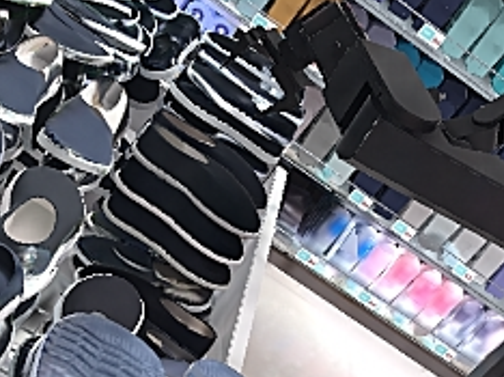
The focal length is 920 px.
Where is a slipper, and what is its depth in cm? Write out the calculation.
Position in the image: (216, 113)
Edges: (170, 83), (279, 157)
Size in the image = √((279 - 170)² + (157 - 83)²) = 132 px
True size ≈ 25.5 cm
Depth = focal length · true size / size in the image = 920 · 25.5 / 132 = 177.7 cm
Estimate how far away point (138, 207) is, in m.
1.518
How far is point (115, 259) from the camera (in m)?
1.567
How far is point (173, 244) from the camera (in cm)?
153.4
